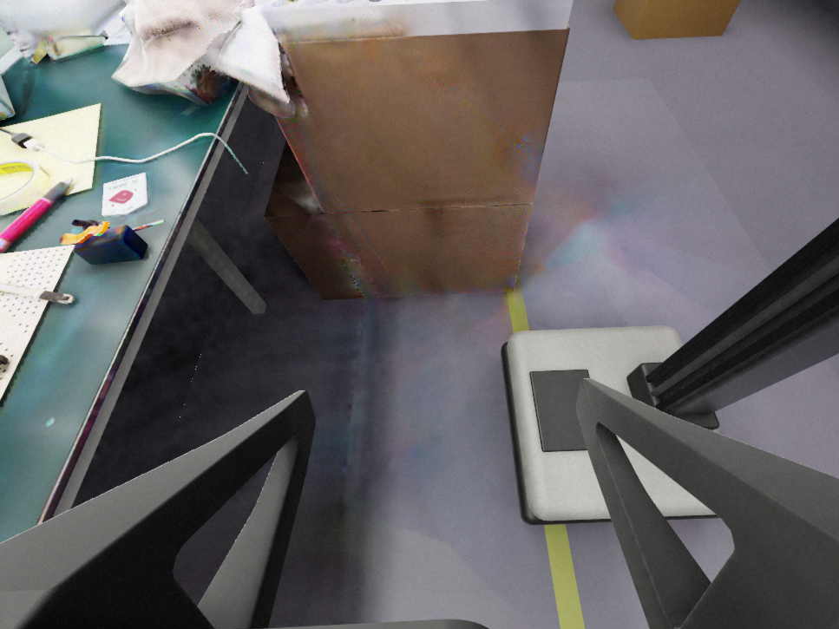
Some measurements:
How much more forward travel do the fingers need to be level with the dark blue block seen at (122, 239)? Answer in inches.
11.4 inches
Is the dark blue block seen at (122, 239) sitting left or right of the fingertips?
Left
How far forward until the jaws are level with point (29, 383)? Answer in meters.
0.179 meters
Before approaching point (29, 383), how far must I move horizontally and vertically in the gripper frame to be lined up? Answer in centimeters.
37.4 centimeters to the left / 12.5 centimeters down
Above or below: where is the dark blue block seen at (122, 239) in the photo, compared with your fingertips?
Above
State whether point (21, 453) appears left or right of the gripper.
Left
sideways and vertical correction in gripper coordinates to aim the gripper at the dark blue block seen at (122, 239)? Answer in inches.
12.9 inches to the left / 1.0 inches down
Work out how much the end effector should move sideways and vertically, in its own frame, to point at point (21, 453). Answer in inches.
13.7 inches to the left / 6.1 inches down
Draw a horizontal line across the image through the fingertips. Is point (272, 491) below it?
Yes
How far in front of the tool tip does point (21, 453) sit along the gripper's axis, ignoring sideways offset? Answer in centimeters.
12.4 centimeters
